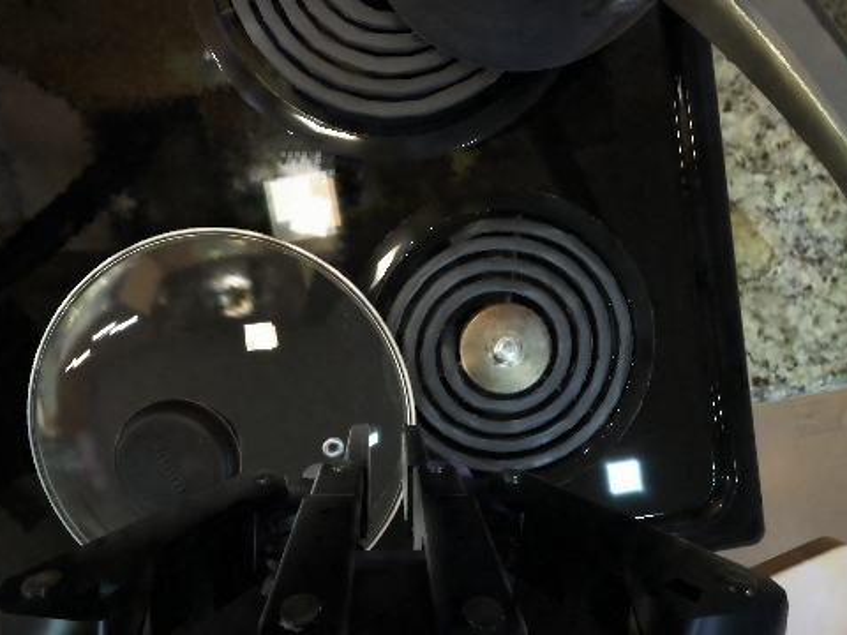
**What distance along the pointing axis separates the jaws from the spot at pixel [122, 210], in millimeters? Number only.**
114

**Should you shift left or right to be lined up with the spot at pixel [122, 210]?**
left

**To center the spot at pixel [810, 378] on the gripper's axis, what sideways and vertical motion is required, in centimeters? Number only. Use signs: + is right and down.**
31.3, 1.4

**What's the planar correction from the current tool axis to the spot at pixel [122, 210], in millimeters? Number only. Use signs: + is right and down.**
-153, -99

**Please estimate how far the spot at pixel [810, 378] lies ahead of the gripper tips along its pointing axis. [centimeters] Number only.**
17.4

